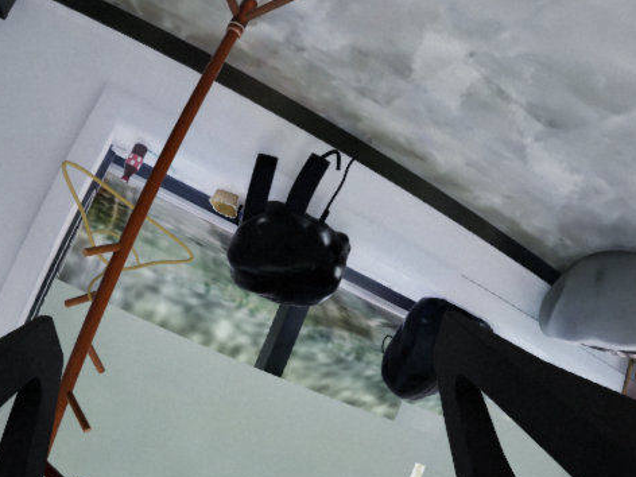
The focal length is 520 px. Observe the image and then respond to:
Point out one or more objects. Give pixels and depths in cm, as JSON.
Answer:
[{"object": "black backpack", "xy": [294, 249], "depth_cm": 165.7}, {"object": "brown wooden coat stand", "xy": [148, 194], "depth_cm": 105.7}]

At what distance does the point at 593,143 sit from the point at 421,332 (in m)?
0.994

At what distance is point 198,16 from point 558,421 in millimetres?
1689

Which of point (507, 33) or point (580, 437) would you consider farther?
point (507, 33)

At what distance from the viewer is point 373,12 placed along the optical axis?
1279mm

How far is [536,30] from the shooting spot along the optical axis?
43.97 inches

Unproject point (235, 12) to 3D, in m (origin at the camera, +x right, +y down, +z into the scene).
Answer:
(-0.196, -0.564, 1.206)

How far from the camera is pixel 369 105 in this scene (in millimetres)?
1711

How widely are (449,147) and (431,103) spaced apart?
0.250m

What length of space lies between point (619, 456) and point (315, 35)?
5.017 ft

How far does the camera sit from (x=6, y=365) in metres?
0.082

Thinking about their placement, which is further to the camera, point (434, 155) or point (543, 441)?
point (434, 155)

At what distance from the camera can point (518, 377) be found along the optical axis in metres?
0.083

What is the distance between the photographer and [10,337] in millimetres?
89

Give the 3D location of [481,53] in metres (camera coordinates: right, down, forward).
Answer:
(0.439, -0.480, 1.273)

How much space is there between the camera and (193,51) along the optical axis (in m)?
1.704

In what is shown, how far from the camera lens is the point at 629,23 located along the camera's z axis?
3.168ft

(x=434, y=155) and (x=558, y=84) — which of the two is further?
(x=434, y=155)
